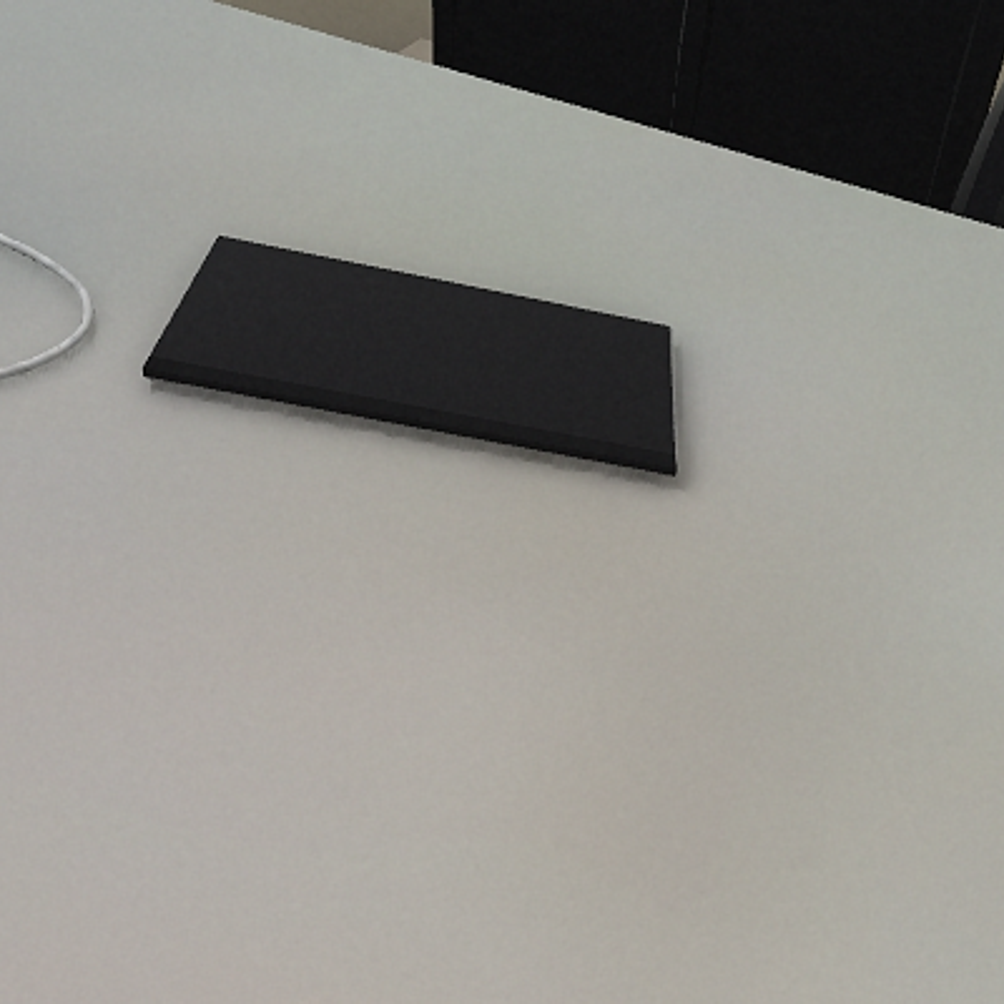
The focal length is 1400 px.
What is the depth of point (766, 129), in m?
1.080
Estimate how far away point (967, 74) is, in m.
0.995
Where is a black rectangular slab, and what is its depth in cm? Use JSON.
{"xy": [340, 327], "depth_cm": 44.4}
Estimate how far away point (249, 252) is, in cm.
47.1
